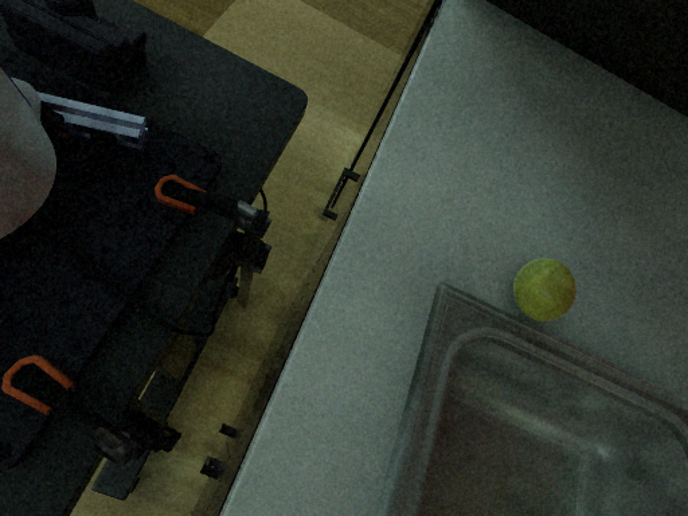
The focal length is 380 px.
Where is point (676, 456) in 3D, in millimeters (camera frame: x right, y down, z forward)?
(369, 220, 427)

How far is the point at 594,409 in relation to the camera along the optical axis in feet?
1.500

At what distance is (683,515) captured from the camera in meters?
0.403

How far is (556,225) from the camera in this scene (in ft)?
1.592

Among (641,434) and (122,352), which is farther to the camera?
(641,434)

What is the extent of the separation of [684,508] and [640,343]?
0.558 feet

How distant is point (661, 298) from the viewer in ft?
1.602

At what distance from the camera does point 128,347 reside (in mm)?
314

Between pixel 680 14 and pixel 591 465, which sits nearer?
pixel 591 465

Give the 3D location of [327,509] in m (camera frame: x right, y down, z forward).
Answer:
(-0.013, 0.195, 0.297)

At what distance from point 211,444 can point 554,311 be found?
973 mm

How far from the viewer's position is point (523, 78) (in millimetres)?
583

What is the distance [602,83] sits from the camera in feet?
2.102

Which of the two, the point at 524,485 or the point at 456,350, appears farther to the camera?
the point at 524,485

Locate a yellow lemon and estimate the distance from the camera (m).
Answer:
(548, 286), 0.375 m

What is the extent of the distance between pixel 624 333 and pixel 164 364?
28.15 inches

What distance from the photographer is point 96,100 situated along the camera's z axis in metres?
0.376

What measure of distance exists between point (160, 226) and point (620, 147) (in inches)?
25.55
